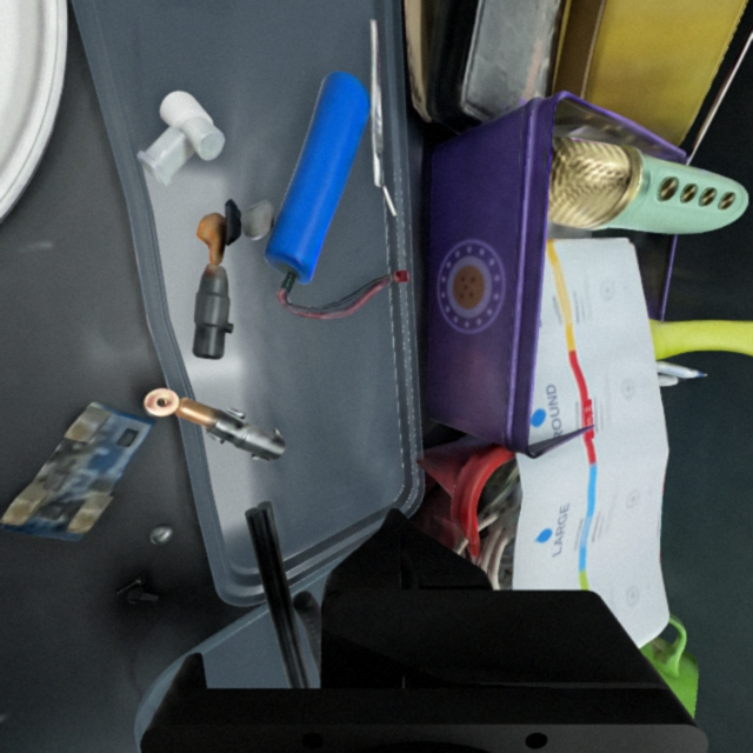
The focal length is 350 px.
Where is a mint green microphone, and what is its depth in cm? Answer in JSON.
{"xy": [626, 190], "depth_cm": 14.6}
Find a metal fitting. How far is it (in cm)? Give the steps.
Pixel: (231, 428)
Endpoints: (144, 393), (284, 450)
Apparent size = √((284 - 144)² + (450 - 393)²) = 151 px
Actual size ≈ 4.9 cm
Depth = focal length · actual size / apparent size = 350 · 4.9 / 151 = 11.4 cm
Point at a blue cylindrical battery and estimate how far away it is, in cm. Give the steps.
Pixel: (322, 152)
Endpoints: (277, 297), (353, 75)
Apparent size = √((353 - 277)² + (297 - 75)²) = 235 px
Actual size ≈ 7.5 cm
Depth = focal length · actual size / apparent size = 350 · 7.5 / 235 = 11.2 cm
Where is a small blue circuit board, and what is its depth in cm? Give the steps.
Pixel: (67, 515)
Endpoints: (52, 454), (112, 499)
Apparent size = √((112 - 52)² + (499 - 454)²) = 75 px
Actual size ≈ 2.1 cm
Depth = focal length · actual size / apparent size = 350 · 2.1 / 75 = 9.8 cm
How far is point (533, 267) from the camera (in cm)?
12.5
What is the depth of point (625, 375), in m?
0.181
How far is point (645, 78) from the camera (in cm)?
15.6
